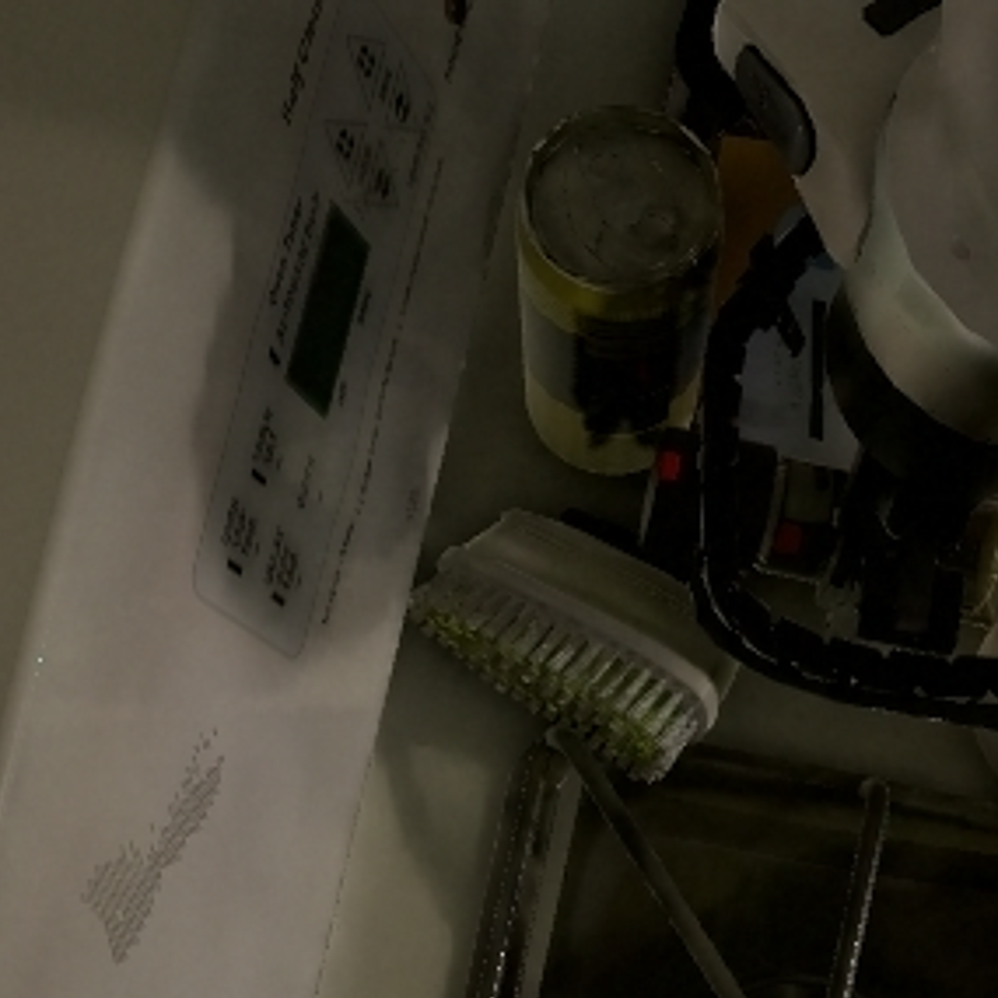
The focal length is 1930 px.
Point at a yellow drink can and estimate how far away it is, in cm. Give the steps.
Pixel: (618, 246)
Endpoints: (518, 288), (713, 288)
Span in pixels = 713 - 518 = 195 px
Real span: about 5.5 cm
Distance = focal length * real span / span in pixels = 1930 * 5.5 / 195 = 54.4 cm
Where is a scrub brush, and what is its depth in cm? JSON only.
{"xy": [534, 576], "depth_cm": 61.1}
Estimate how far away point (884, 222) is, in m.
0.397
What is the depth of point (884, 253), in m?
0.402
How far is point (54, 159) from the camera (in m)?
0.364
